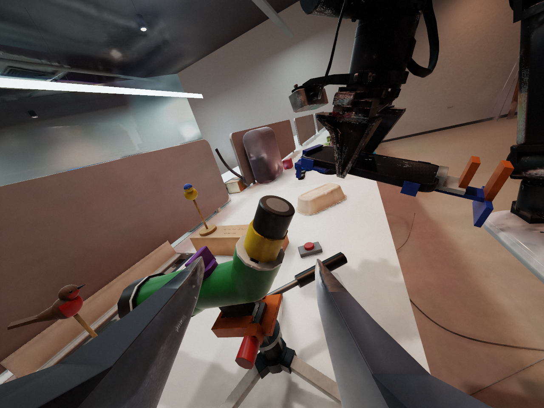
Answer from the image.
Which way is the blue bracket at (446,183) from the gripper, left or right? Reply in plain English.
right
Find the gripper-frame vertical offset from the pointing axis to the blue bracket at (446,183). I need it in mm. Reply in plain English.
You need 6 mm up.
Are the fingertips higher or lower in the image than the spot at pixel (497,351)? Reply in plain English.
The fingertips are higher in the image.
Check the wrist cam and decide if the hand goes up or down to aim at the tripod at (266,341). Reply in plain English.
That's a move down.
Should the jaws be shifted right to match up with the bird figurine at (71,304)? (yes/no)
no
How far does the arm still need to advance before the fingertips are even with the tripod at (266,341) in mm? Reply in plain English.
About 29 mm, forward only.
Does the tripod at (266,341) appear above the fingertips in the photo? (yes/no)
No.
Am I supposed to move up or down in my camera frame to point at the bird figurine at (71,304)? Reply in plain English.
Move down in the image.
